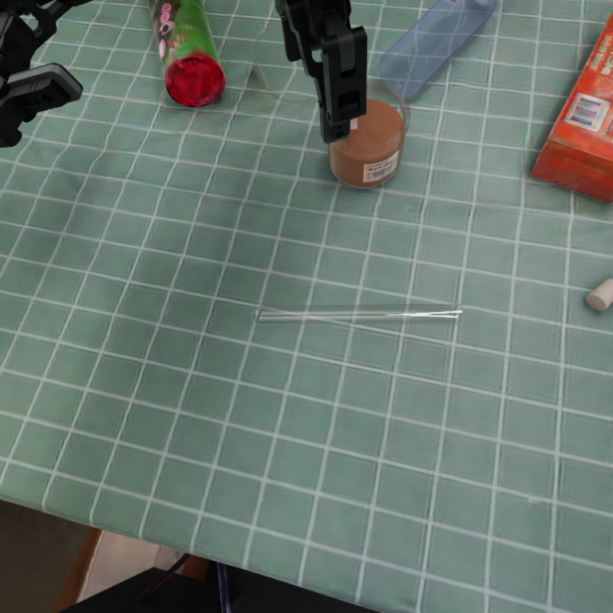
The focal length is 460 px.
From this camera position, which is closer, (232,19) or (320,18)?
(320,18)

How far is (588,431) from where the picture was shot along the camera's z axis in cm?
39.3

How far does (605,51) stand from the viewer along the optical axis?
1.492 feet

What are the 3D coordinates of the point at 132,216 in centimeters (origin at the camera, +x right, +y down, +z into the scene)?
(-19.2, -9.9, 50.8)

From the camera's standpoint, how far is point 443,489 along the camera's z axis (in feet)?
1.271

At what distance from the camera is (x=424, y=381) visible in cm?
41.9

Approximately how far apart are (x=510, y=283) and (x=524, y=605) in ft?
0.883

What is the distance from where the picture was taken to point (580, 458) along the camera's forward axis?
386mm

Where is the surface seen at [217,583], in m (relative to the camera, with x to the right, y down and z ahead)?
(-0.167, 0.520, 0.865)

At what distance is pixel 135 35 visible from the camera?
604mm

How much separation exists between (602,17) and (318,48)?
44.9 cm

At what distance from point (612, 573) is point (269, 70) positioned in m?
0.607

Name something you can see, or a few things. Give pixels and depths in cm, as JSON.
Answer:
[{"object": "brown jar", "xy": [363, 167], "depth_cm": 45.7}, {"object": "green chip can", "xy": [182, 25], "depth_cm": 51.0}, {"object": "small cork", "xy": [595, 299], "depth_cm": 41.7}, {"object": "translucent blue bottle", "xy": [421, 58], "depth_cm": 48.4}, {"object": "clear rod", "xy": [301, 314], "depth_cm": 43.1}]

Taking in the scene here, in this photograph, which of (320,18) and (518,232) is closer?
(320,18)

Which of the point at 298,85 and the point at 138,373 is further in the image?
the point at 298,85

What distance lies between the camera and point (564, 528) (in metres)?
0.370

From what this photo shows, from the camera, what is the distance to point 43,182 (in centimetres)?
53.6

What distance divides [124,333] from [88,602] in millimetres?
304
